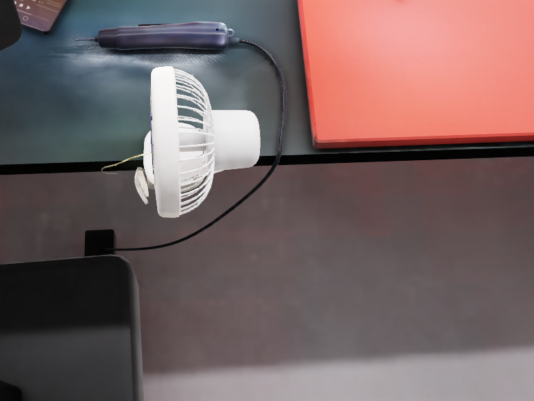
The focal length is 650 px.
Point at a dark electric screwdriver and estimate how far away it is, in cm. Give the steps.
Position in the image: (198, 36)
Edge pixels: (156, 23), (156, 47)
Span in the image = 47 - 23 = 24 px
Actual span: about 3.5 cm
Depth = focal length * actual span / span in the image = 650 * 3.5 / 24 = 94.8 cm
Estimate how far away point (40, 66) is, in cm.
93.1
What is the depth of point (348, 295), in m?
1.637
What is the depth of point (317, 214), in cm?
171.0
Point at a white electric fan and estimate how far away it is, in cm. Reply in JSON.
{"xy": [238, 146], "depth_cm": 76.2}
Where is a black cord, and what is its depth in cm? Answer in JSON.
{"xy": [224, 213], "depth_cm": 112.2}
